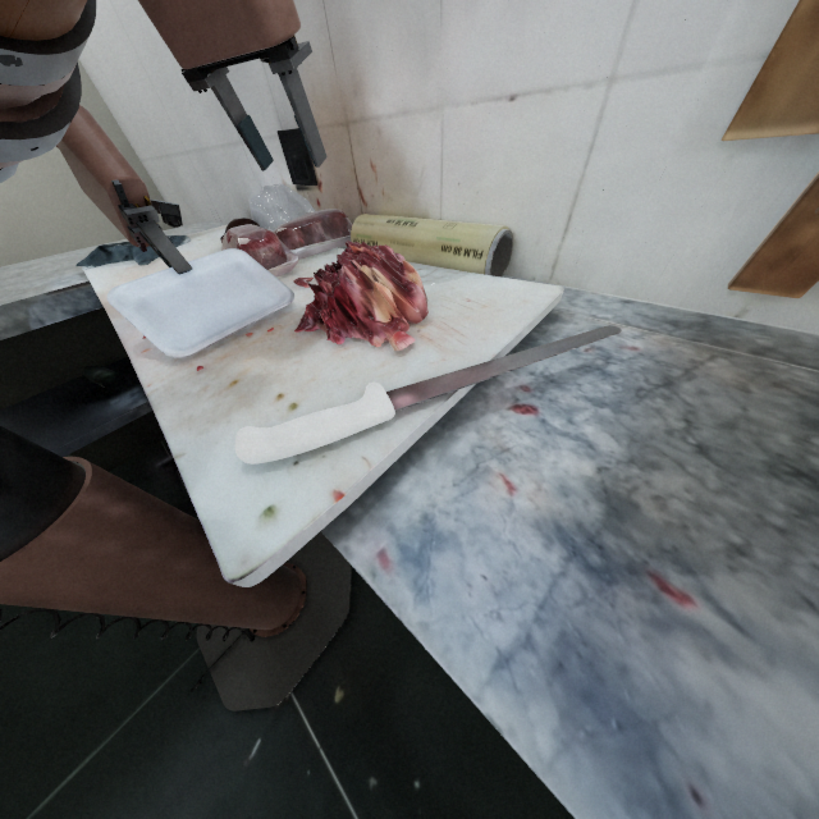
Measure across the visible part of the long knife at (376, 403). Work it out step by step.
Actual size: about 35.5 cm
Edge pixels: (236, 452), (569, 336)
Size in the image = sqrt((569 - 236)^2 + (452 - 336)^2) = 353 px
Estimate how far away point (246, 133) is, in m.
0.30
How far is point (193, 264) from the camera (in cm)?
41.1
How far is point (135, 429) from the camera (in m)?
1.40
